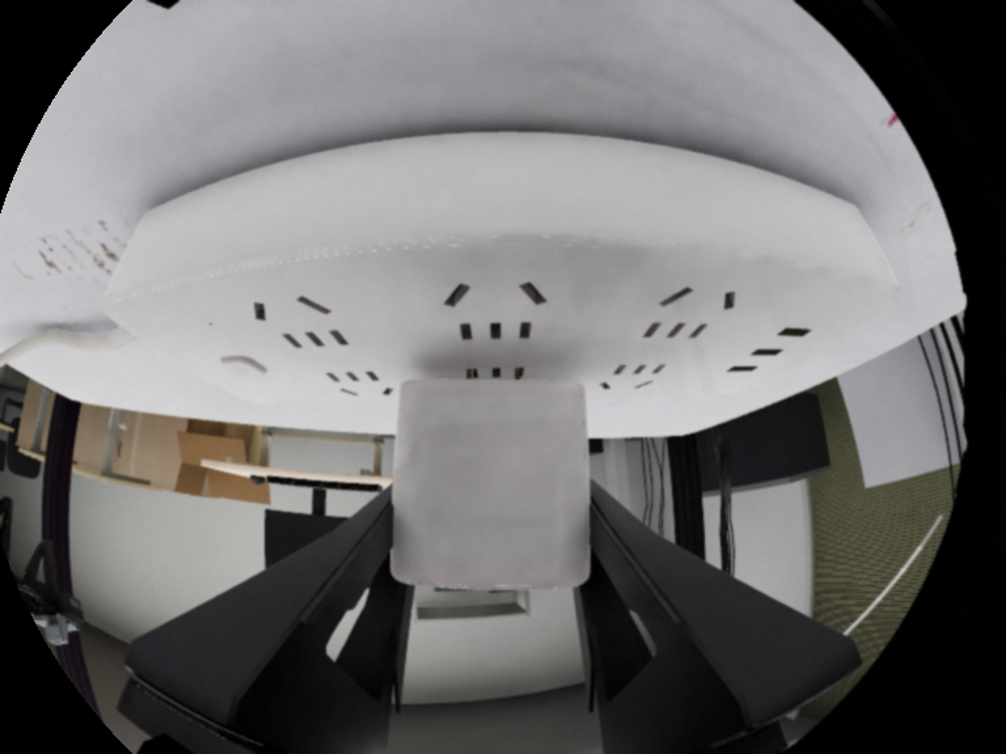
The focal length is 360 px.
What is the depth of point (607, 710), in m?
0.06
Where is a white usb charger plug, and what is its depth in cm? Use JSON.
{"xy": [459, 441], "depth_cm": 8.0}
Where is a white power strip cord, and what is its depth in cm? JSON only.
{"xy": [126, 337], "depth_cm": 9.2}
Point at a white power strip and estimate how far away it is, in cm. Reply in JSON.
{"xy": [646, 278], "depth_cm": 5.9}
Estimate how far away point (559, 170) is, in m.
0.06
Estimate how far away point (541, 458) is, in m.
0.08
